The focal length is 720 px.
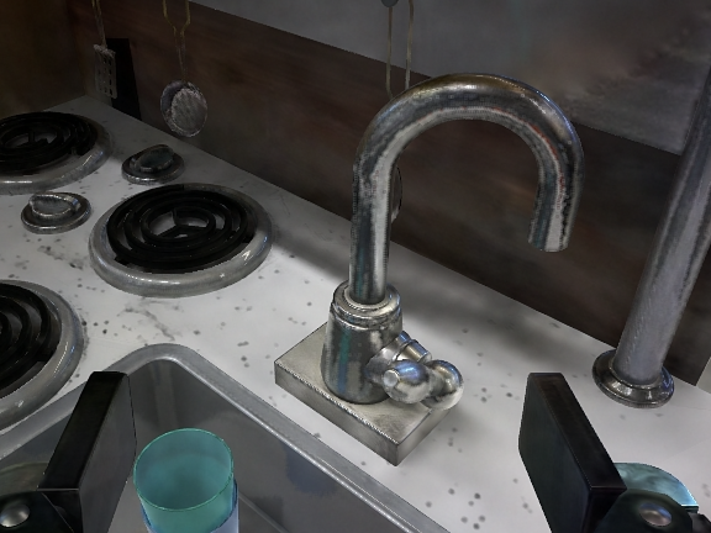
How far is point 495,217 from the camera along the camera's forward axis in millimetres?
467

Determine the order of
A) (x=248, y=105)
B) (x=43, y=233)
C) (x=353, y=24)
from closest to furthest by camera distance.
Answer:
(x=353, y=24) → (x=43, y=233) → (x=248, y=105)

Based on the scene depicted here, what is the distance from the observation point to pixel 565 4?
1.143 ft

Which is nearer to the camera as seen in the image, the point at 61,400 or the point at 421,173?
the point at 61,400

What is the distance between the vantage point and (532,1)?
0.358 m

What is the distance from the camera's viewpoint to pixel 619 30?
33.9 centimetres

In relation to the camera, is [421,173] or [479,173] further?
[421,173]

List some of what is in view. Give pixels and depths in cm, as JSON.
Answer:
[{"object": "tap lever", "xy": [409, 381], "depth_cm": 31.2}, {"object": "stove knob", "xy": [158, 163], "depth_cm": 59.8}, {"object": "teal cup", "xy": [173, 483], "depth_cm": 37.5}, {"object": "hanging spatula", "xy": [110, 57], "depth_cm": 56.4}, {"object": "hanging utensil", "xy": [180, 114], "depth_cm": 53.6}, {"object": "faucet", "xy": [443, 100], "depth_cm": 29.1}]

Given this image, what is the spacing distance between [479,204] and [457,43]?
11.2cm

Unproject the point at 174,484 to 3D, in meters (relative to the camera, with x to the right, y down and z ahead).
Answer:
(-0.096, 0.116, 0.376)

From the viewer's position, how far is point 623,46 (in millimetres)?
341

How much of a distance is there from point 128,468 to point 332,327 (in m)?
0.220

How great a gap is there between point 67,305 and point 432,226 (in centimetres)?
25.0

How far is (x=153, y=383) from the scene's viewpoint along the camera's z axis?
0.436 meters

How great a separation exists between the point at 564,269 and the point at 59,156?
0.421 meters

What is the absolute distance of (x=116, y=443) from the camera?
0.464ft

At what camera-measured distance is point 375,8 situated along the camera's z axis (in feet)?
1.375

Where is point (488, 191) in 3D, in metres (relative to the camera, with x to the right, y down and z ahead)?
(0.084, -0.047, 0.461)
